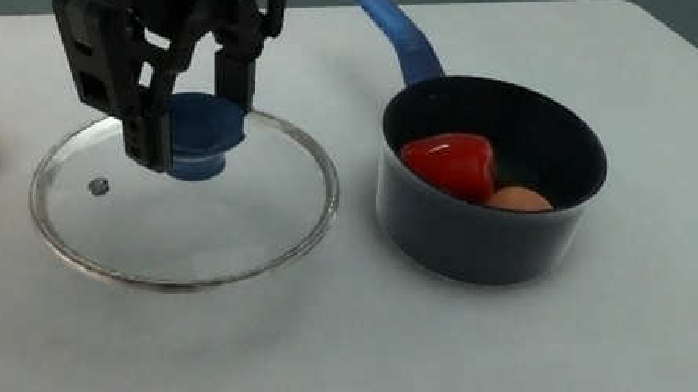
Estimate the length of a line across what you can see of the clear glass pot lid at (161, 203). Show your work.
Real size ≈ 16.7 cm
Edge pixels: (41, 240), (326, 153)
Size in the image = √((326 - 41)² + (240 - 153)²) = 298 px
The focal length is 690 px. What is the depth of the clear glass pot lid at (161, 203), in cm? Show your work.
Distance from the camera = focal length · real size / size in the image = 690 · 16.7 / 298 = 38.7 cm
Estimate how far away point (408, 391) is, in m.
0.426
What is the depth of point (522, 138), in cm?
60.7
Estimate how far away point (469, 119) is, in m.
0.606
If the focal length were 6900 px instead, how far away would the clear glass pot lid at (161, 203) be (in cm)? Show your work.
Distance from the camera = focal length · real size / size in the image = 6900 · 16.7 / 298 = 386.7 cm
